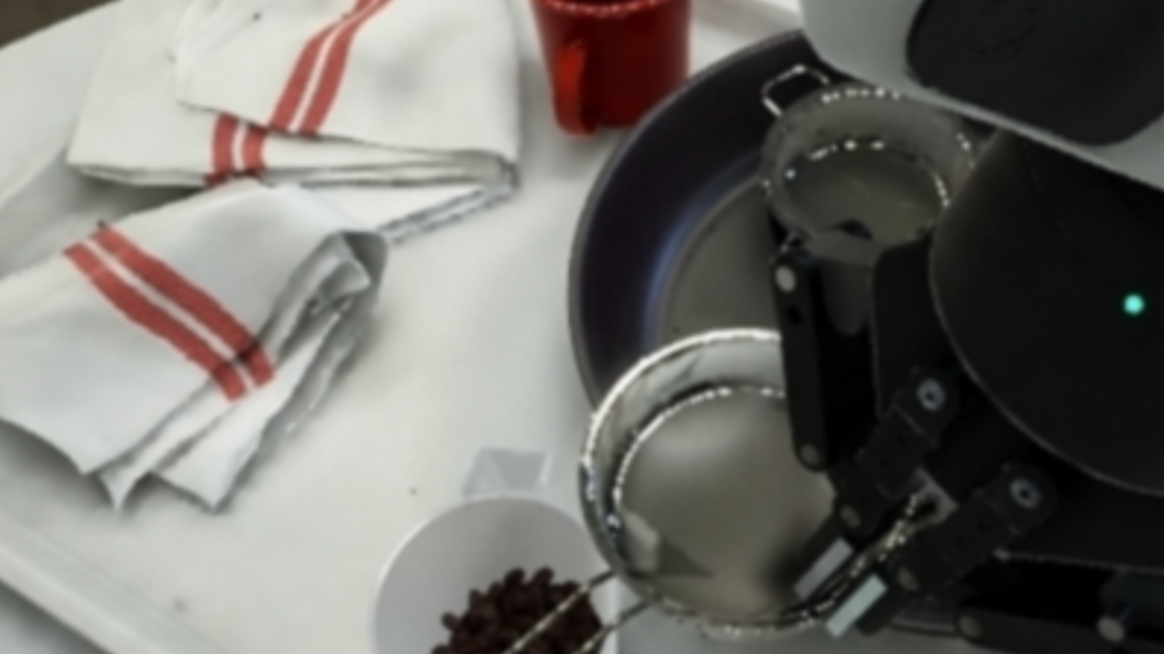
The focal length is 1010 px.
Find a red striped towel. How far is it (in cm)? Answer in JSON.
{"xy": [271, 33], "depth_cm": 53.7}
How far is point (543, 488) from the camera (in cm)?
34.9
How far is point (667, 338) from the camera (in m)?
0.47
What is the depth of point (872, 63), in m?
0.11
